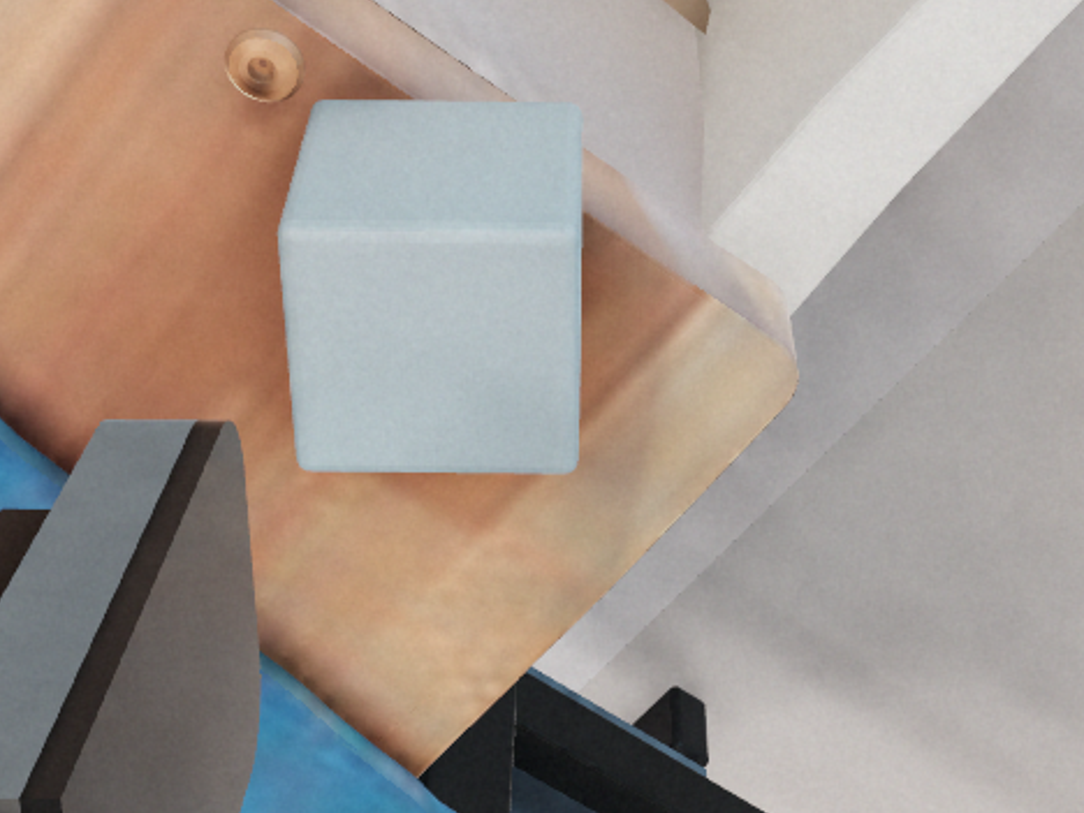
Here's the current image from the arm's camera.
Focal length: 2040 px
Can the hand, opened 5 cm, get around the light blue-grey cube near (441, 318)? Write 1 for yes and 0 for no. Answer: 1
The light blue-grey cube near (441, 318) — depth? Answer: 164 mm.
